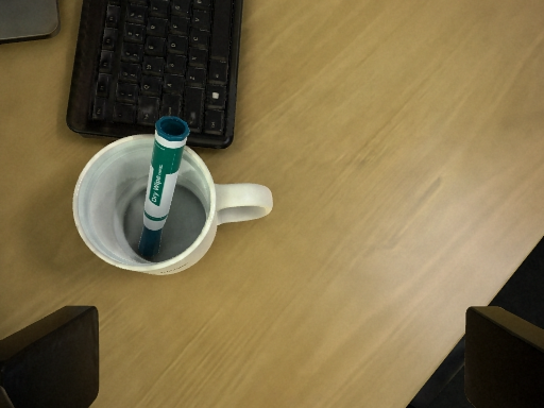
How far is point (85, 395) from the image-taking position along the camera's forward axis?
0.317 feet

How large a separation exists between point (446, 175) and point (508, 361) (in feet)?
1.202

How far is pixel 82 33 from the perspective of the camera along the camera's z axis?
1.276 feet

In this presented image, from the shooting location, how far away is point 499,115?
1.454 ft

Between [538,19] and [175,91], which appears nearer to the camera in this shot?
[175,91]

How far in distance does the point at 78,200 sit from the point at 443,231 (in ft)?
1.026

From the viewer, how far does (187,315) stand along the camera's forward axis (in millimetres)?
380

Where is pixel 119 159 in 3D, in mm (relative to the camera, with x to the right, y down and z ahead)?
(-104, -30, 304)

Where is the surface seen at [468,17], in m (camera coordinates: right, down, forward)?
(0.202, -0.192, 0.461)

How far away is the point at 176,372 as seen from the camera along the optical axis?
37.1 centimetres

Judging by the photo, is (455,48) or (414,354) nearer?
(414,354)

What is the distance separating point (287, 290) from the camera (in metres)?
0.392

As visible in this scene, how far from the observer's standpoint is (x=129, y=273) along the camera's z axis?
1.252ft

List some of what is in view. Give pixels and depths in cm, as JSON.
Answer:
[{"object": "marker", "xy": [155, 199], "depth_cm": 30.4}]

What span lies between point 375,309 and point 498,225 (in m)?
0.144

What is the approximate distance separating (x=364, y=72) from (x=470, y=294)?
23.1 cm

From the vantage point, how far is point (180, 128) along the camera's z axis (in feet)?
0.907
